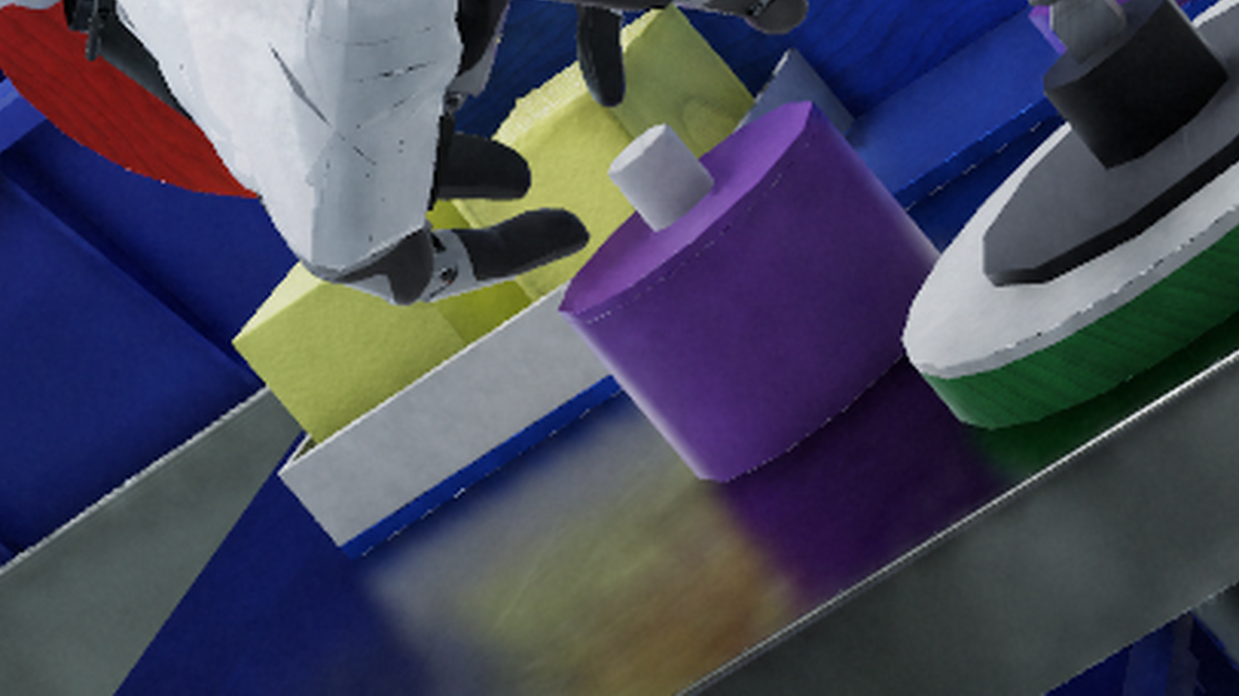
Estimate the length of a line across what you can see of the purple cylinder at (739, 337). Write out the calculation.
Real size ≈ 7.1 cm
Endpoints: (647, 415), (900, 205)
Size in pixels = √((900 - 647)² + (415 - 205)²) = 329 px
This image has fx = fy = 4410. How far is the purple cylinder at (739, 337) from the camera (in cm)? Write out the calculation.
Distance from the camera = focal length × real size / size in pixels = 4410 × 7.1 / 329 = 95.2 cm
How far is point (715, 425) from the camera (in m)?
0.944
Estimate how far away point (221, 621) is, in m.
1.197
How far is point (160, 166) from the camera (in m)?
1.192
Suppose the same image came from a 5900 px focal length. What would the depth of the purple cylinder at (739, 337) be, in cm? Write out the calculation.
Distance from the camera = focal length × real size / size in pixels = 5900 × 7.1 / 329 = 127.3 cm
